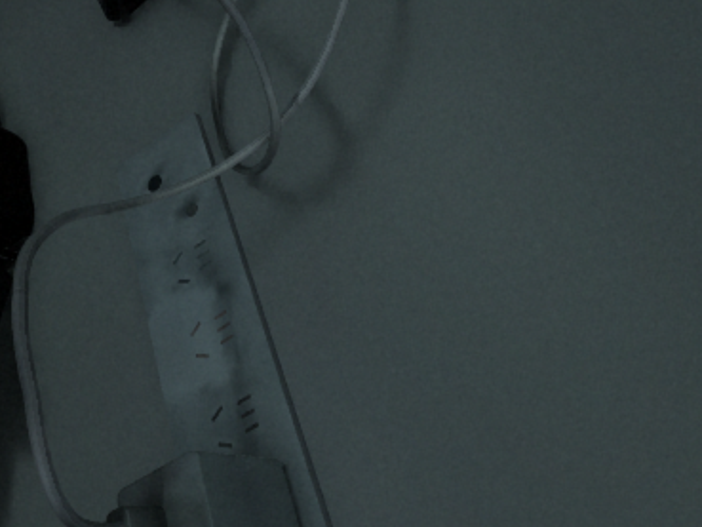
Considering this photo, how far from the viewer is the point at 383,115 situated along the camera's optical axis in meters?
0.293

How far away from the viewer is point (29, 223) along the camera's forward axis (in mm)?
384

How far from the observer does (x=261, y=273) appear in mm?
296

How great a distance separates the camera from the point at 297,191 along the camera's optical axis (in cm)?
30.2

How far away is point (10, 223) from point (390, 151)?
231mm

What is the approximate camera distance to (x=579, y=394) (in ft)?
0.711

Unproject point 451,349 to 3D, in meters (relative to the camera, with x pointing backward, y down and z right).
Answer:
(-0.243, 0.032, 0.038)

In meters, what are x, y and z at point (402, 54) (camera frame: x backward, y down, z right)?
(-0.299, -0.100, 0.025)

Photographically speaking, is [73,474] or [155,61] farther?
[155,61]

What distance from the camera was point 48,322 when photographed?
35.4 cm

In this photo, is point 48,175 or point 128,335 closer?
point 128,335

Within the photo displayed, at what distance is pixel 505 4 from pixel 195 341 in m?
0.208

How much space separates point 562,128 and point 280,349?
148mm

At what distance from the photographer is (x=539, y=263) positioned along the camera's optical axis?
0.237 m

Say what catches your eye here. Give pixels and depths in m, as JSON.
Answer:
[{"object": "white charger plug", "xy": [196, 512], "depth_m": 0.204}, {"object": "white charging cable", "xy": [21, 339], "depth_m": 0.179}]

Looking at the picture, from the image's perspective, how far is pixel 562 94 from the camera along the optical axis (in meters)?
0.254

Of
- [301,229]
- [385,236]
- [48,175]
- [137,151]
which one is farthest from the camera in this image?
[48,175]

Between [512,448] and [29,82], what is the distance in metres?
0.406
